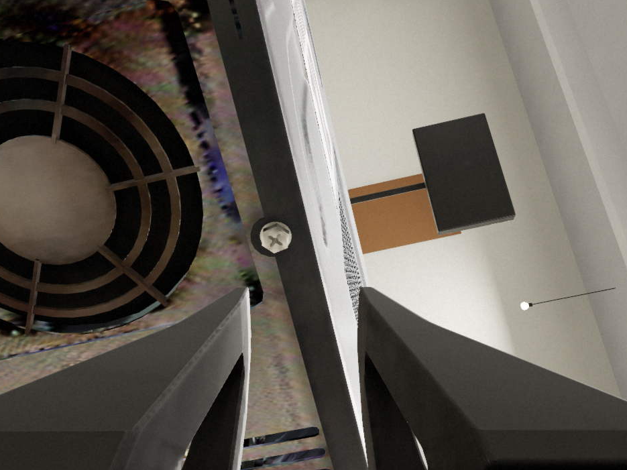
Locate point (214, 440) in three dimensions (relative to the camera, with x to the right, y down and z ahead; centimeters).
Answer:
(-1.7, 3.5, 10.9)

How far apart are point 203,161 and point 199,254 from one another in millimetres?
25

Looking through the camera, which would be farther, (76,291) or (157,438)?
(76,291)

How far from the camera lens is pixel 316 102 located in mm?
280

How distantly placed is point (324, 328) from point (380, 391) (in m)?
0.05

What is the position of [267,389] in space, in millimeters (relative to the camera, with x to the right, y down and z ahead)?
(-13, 43, 179)

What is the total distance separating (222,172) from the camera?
0.499 ft

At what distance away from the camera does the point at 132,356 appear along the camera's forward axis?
0.250ft

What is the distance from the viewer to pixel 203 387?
0.265 feet

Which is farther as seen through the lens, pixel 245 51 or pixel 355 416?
pixel 355 416

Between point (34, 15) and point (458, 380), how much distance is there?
0.12 metres

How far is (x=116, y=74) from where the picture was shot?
0.483 feet

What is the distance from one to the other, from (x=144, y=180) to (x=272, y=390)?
69 mm

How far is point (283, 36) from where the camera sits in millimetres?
176

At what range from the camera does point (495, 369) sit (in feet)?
0.23

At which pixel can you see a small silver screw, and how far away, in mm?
(273,236), 153 mm

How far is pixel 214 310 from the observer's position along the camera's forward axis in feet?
0.34

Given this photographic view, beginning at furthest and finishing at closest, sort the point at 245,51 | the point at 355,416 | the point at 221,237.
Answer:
1. the point at 355,416
2. the point at 221,237
3. the point at 245,51
